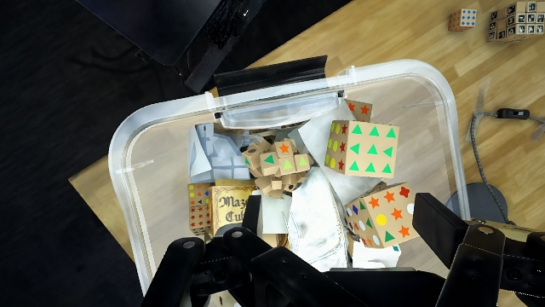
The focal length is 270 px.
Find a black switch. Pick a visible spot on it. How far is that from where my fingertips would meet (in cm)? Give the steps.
Where the fingertips would meet: pixel (332, 199), depth: about 16.9 cm
Black switch: pixel (524, 114), depth: about 54.6 cm
Ahead = object depth - fingertip depth = 54.6 - 16.9 = 37.7 cm
Right of the fingertips: about 46.7 cm
Down from the fingertips: about -10.6 cm
Distance = sqrt(ahead^2 + right^2 + down^2) = sqrt(37.7^2 + 46.7^2 + (-10.6)^2) = 60.9 cm
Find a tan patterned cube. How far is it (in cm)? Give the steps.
Position in the image: (379, 210)
Opposite edges: (375, 190), (395, 244)
Span in the image = sqrt((395 - 375)^2 + (244 - 190)^2) = 58 px
True span: about 5.9 cm
Depth = focal length * true span / span in the image = 270 * 5.9 / 58 = 27.5 cm
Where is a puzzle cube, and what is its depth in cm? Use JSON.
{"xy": [515, 25], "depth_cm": 48.1}
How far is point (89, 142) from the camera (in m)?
1.16
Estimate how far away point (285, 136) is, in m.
0.37
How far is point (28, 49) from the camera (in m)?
1.09
